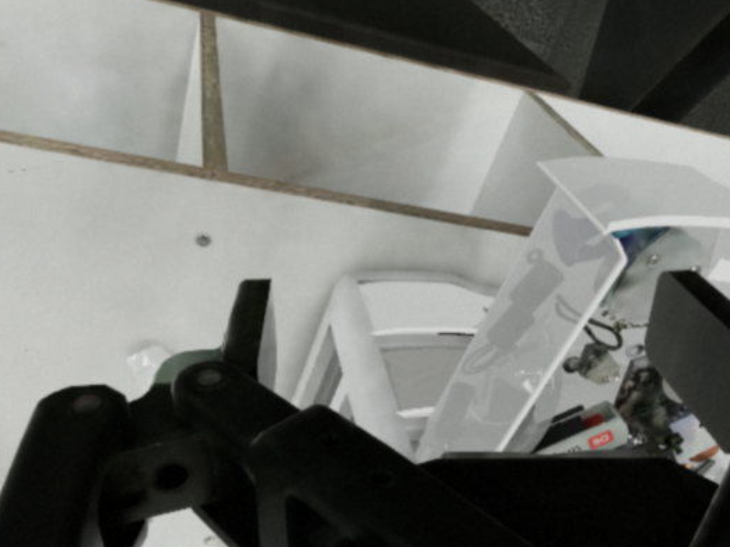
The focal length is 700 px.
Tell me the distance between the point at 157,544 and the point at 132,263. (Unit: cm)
23.5 cm.
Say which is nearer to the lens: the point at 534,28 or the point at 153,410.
The point at 153,410.
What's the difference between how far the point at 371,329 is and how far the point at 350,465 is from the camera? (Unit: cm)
25.0 cm.
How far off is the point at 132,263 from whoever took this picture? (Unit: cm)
34.5 cm.
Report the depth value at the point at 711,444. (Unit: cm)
31.5 cm.
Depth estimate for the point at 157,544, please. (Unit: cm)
47.1 cm.
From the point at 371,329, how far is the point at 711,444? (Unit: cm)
15.8 cm.
